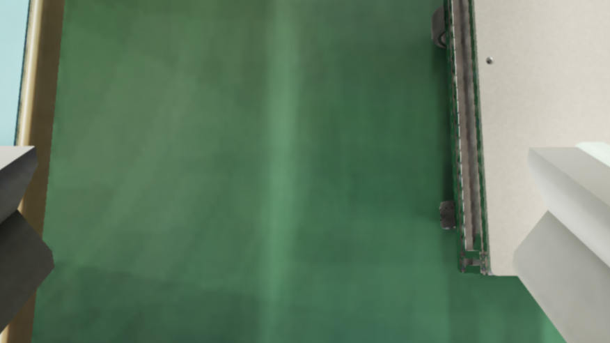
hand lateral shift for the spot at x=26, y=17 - Left: 14.3 cm
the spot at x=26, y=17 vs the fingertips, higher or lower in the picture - Higher
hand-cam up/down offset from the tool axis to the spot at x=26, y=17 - Up: 1.3 cm
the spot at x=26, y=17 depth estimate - 29.8 cm
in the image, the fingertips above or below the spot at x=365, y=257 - Above
